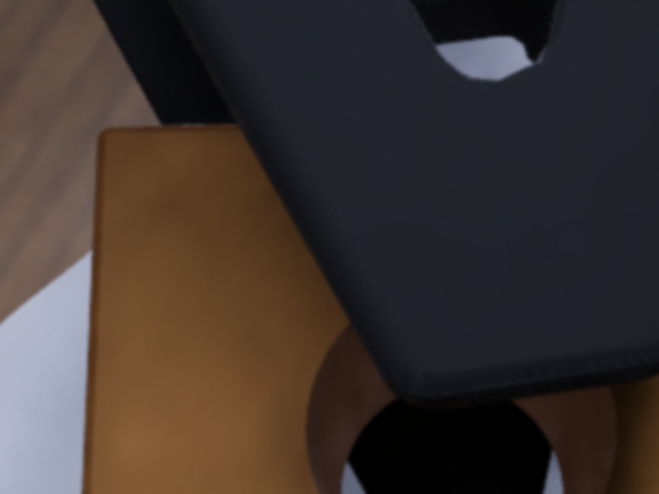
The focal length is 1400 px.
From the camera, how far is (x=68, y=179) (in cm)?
22.9

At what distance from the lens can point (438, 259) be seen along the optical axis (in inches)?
2.61

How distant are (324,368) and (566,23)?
3.6 centimetres

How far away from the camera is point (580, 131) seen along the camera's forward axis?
0.066m

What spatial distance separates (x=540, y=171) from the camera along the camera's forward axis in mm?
66

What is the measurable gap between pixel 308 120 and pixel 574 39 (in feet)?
0.044

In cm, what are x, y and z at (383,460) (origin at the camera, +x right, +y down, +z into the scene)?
(0.5, 2.1, 14.0)

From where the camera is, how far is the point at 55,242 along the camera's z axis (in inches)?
8.92

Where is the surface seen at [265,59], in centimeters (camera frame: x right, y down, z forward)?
(-0.3, -0.9, 6.8)

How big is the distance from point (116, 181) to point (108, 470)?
2.0 centimetres

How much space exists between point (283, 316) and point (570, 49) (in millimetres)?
34

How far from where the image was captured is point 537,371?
6.6 cm

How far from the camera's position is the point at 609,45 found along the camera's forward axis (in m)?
0.067

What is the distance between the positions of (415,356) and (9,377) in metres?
0.162

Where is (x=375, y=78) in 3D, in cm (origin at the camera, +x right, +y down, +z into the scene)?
(0.2, -0.8, 6.7)

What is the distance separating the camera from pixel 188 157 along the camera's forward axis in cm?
9.8

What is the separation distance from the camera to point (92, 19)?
0.237m
